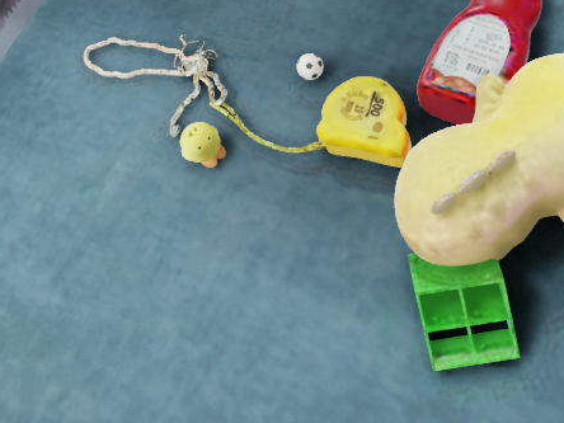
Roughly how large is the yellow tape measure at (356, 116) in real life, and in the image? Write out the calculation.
True size: about 7.0 cm
Edges: (322, 109), (405, 126)
Size in the image = sqrt((405 - 322)^2 + (126 - 109)^2) = 85 px
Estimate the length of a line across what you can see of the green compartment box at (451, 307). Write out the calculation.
True size: about 6.8 cm
Edges: (420, 314), (507, 296)
Size in the image = sqrt((507 - 420)^2 + (314 - 296)^2) = 89 px
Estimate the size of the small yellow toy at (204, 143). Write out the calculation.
True size: about 4.1 cm
Edges: (181, 135), (225, 151)
Size in the image = sqrt((225 - 181)^2 + (151 - 135)^2) = 47 px
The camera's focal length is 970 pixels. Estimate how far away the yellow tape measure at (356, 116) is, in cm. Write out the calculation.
Distance from the camera = focal length * true size / size in the image = 970 * 7.0 / 85 = 79.9 cm
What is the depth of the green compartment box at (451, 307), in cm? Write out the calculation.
Distance from the camera = focal length * true size / size in the image = 970 * 6.8 / 89 = 74.1 cm
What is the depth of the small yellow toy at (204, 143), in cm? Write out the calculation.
Distance from the camera = focal length * true size / size in the image = 970 * 4.1 / 47 = 84.6 cm
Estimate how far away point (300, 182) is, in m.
0.812
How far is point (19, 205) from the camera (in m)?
0.843
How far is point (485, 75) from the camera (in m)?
0.761
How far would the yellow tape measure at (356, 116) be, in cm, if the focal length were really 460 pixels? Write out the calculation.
Distance from the camera = focal length * true size / size in the image = 460 * 7.0 / 85 = 37.9 cm
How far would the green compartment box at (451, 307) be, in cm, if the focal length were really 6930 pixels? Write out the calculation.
Distance from the camera = focal length * true size / size in the image = 6930 * 6.8 / 89 = 529.5 cm
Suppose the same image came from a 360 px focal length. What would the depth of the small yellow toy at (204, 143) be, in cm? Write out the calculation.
Distance from the camera = focal length * true size / size in the image = 360 * 4.1 / 47 = 31.4 cm
